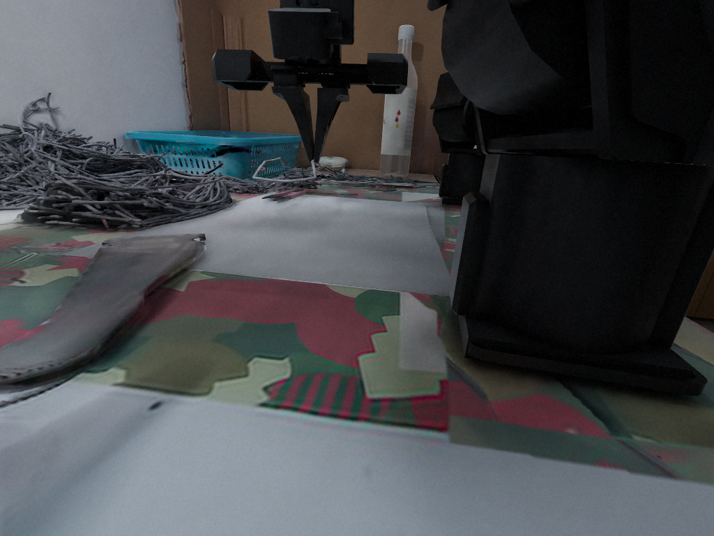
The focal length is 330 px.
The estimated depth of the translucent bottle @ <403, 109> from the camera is 642 mm.
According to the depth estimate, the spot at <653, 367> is 95 mm from the camera.
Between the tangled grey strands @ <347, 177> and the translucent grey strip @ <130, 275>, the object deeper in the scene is the tangled grey strands.
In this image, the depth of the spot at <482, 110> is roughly 136 mm.
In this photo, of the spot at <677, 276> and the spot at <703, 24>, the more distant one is the spot at <677, 276>.
